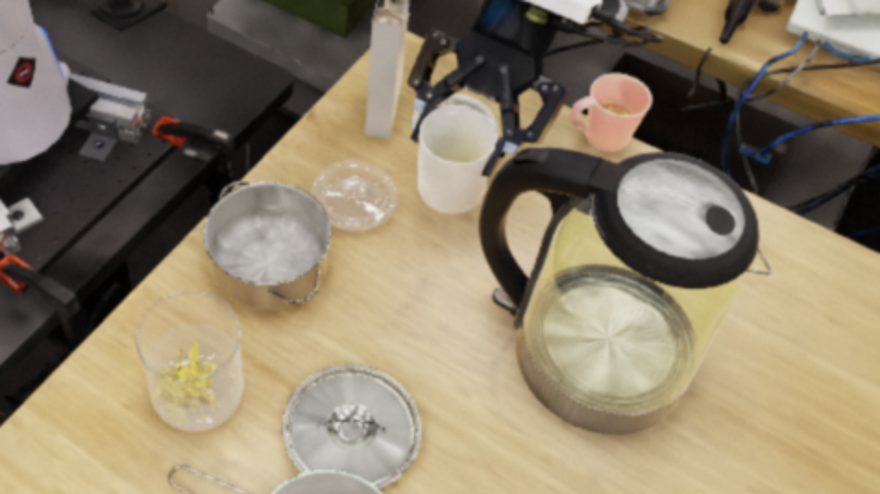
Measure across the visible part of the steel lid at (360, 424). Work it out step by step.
Real size ≈ 12.1 cm
Opposite edges: (284, 409), (421, 437)
Size in the image = √((421 − 284)² + (437 − 409)²) = 140 px
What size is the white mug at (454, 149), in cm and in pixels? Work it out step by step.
Real size ≈ 10.4 cm
Opposite edges: (439, 210), (465, 105)
Size in the image = √((465 − 439)² + (210 − 105)²) = 108 px
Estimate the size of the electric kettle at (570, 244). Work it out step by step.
Real size ≈ 20.8 cm
Opposite edges: (488, 187), (710, 343)
Size in the image = √((710 − 488)² + (343 − 187)²) = 271 px
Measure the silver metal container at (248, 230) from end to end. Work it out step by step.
Real size ≈ 12.7 cm
Opposite edges: (267, 181), (267, 308)
Size in the image = 308 − 181 = 127 px
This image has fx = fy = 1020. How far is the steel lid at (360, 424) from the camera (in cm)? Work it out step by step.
Distance = focal length × real size / size in the image = 1020 × 12.1 / 140 = 88.2 cm
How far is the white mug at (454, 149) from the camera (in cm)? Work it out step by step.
Distance = focal length × real size / size in the image = 1020 × 10.4 / 108 = 98.2 cm
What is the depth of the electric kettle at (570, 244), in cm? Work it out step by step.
Distance = focal length × real size / size in the image = 1020 × 20.8 / 271 = 78.3 cm
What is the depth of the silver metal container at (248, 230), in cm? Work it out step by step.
Distance = focal length × real size / size in the image = 1020 × 12.7 / 127 = 102.0 cm
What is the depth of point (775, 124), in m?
2.038
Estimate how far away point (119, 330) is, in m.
0.954
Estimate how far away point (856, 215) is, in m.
1.980
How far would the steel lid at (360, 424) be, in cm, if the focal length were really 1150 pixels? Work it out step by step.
Distance = focal length × real size / size in the image = 1150 × 12.1 / 140 = 99.4 cm
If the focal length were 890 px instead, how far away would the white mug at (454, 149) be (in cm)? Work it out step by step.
Distance = focal length × real size / size in the image = 890 × 10.4 / 108 = 85.7 cm
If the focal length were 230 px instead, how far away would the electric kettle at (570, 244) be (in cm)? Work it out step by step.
Distance = focal length × real size / size in the image = 230 × 20.8 / 271 = 17.7 cm
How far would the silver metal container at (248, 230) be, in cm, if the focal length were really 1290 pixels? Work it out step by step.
Distance = focal length × real size / size in the image = 1290 × 12.7 / 127 = 129.0 cm
